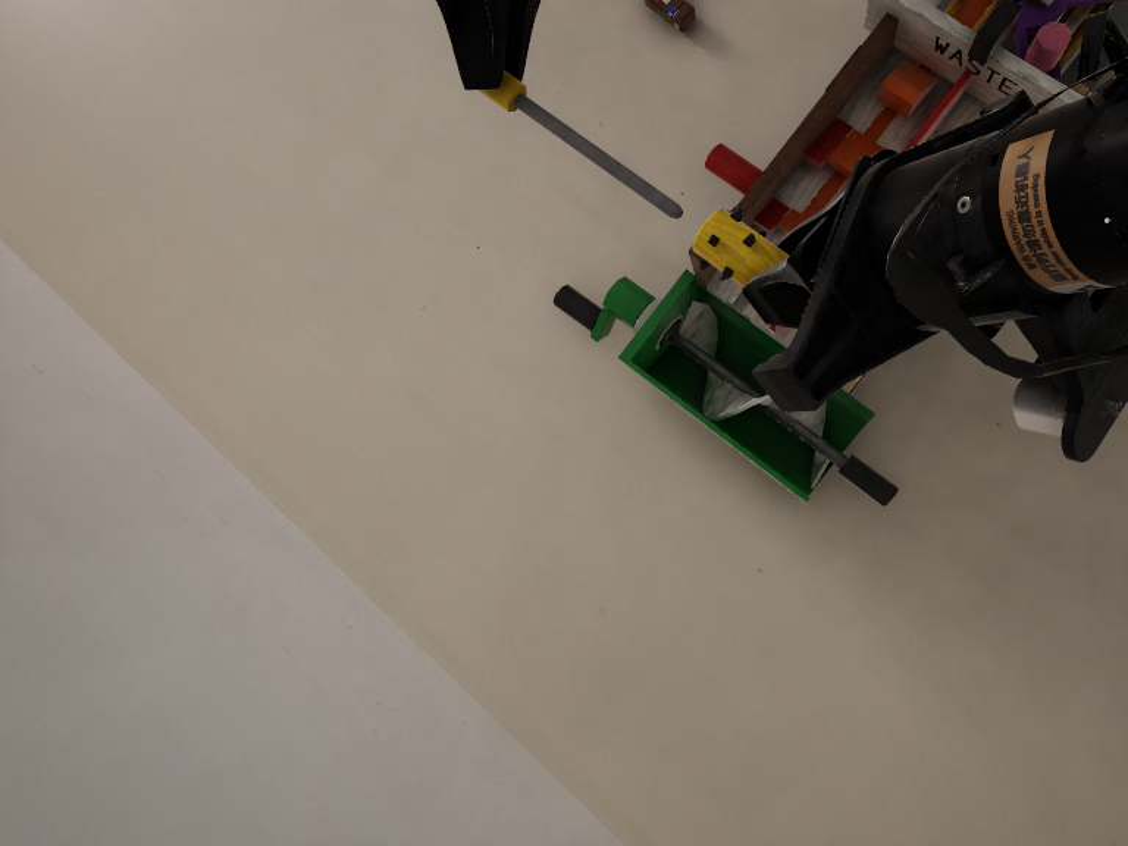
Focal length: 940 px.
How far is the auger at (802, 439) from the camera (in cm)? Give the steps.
Actual span: about 15.9 cm
Endpoints: (668, 329), (883, 506)
Span in pixels = sqrt((883 - 668)^2 + (506 - 329)^2) = 278 px
Distance from the camera = focal length * actual span / span in pixels = 940 * 15.9 / 278 = 53.8 cm
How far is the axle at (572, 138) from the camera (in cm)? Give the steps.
Actual span: about 12.3 cm
Endpoints: (500, 86), (681, 216)
Span in pixels = sqrt((681 - 500)^2 + (216 - 86)^2) = 223 px
Distance from the camera = focal length * actual span / span in pixels = 940 * 12.3 / 223 = 51.8 cm
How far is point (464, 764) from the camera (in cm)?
53.7
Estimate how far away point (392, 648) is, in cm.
60.4
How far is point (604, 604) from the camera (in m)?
0.615
